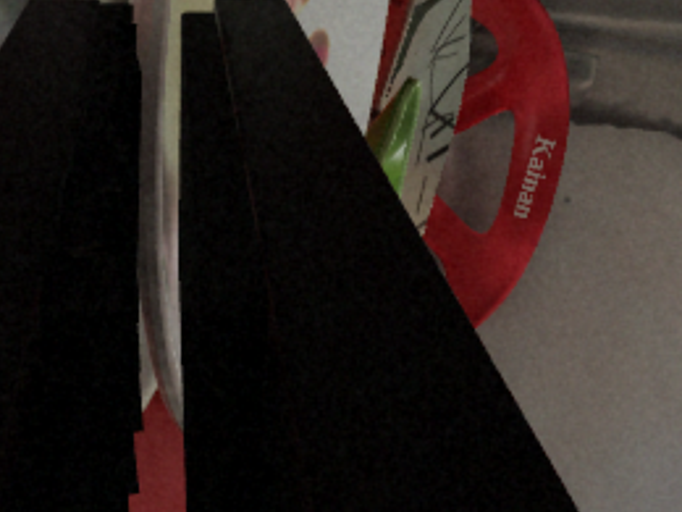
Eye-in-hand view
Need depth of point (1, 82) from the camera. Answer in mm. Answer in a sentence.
Point (1, 82) appears at a camera distance of 54 millimeters.
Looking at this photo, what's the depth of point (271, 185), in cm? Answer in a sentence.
Point (271, 185) is at a depth of 4.5 centimeters.
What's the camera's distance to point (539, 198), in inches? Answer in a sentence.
The distance from the camera to point (539, 198) is 35.9 inches.
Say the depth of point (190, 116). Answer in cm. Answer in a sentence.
Seen from the camera, point (190, 116) lies at a depth of 5.4 centimeters.
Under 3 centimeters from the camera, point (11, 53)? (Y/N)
N.
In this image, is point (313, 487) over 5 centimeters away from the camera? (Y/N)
N.
